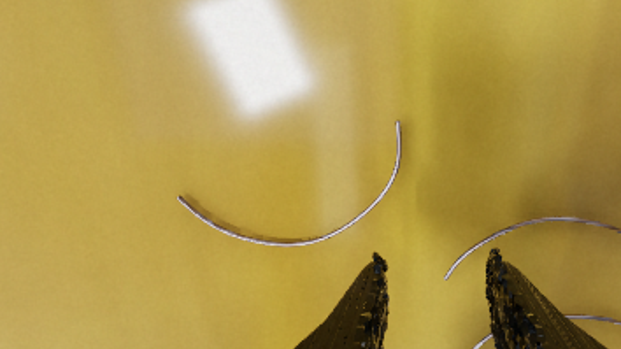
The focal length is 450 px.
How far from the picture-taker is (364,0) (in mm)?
117

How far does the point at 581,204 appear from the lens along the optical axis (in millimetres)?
132

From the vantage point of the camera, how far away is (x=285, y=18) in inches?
4.90

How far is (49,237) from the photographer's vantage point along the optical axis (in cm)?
18.3

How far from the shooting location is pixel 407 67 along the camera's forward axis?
123mm

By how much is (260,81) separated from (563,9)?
8.9cm

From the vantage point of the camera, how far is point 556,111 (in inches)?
4.68

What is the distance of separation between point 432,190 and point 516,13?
2.42 inches

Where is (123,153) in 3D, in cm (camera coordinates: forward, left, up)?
(15.9, 5.5, 0.9)

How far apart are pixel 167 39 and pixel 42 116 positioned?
0.161 ft

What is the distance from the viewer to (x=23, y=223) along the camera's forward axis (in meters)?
0.182

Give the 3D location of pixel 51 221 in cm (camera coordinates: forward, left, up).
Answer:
(17.9, 8.2, -1.3)

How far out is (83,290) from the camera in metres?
0.193

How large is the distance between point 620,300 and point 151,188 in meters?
0.167

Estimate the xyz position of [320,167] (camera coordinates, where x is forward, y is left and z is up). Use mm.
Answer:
(146, -5, 3)

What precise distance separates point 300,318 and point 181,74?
9.8cm

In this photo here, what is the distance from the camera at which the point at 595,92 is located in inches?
4.46
